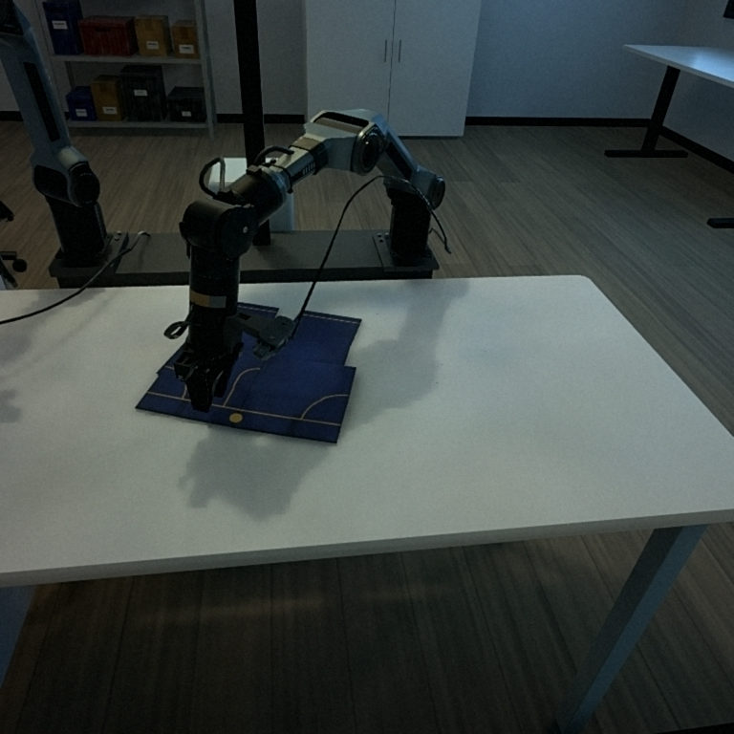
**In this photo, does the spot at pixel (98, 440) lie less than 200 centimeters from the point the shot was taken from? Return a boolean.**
True

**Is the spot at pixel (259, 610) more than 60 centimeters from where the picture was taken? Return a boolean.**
True

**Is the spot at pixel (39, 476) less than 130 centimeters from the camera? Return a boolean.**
True

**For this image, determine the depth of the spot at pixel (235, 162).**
Its depth is about 126.9 centimeters.

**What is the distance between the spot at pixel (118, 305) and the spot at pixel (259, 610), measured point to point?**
Just about 78.7 centimeters.

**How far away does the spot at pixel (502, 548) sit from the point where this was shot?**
Estimated at 153.9 centimeters.

